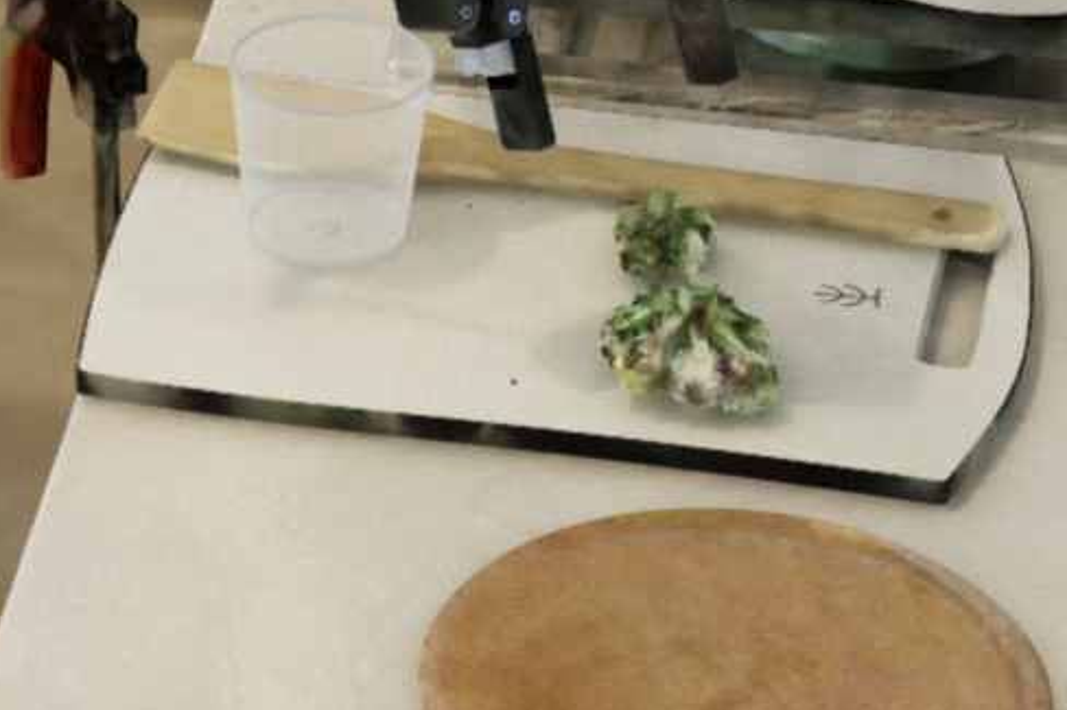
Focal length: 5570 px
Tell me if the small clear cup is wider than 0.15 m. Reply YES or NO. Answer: NO
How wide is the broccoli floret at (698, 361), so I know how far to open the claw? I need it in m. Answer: About 0.06 m across.
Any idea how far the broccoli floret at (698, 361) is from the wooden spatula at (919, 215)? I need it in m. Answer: 0.15 m
